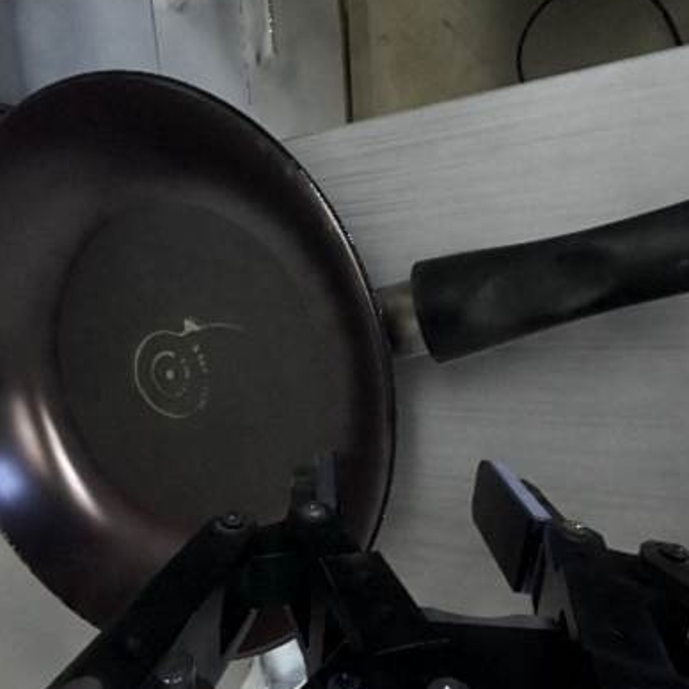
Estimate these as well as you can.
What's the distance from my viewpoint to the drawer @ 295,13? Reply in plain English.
Somewhere near 87.1 cm.
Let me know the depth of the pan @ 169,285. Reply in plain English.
Looks like 29.5 cm.
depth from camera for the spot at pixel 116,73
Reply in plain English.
Depth: 22.2 cm.
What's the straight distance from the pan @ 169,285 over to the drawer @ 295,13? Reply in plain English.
Somewhere around 76.9 cm.
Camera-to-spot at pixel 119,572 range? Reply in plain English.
That's 31.4 cm.
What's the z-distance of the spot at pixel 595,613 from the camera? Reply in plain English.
Somewhere near 8.6 cm.
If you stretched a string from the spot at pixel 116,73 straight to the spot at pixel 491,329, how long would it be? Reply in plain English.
About 19.5 cm, straight-line.
